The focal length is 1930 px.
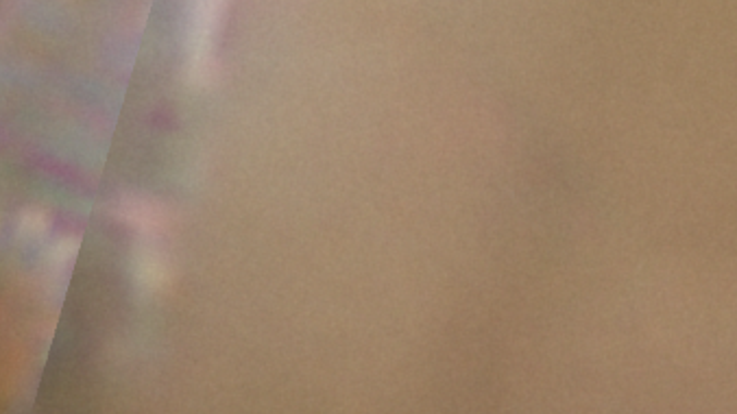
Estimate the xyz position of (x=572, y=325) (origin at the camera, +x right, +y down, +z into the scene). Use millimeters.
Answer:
(22, 13, 210)

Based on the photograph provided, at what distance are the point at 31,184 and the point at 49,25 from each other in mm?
17

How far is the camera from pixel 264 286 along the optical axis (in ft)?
0.676

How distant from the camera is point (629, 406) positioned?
21.3 centimetres

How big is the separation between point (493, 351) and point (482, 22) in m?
0.036

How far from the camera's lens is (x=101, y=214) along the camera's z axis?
0.203 metres

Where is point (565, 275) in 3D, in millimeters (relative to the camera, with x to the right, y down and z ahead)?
(21, 7, 209)

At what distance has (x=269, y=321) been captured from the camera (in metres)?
0.207

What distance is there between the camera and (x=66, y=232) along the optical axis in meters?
0.201

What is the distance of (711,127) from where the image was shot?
0.207 meters

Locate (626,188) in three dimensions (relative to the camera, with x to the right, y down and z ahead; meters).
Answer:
(0.027, -0.002, 0.207)

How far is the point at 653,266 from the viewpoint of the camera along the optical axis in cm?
21.0

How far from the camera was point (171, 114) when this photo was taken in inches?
7.92

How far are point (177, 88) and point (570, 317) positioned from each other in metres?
0.049

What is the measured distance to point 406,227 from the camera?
0.677ft

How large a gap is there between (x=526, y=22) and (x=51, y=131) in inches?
1.99
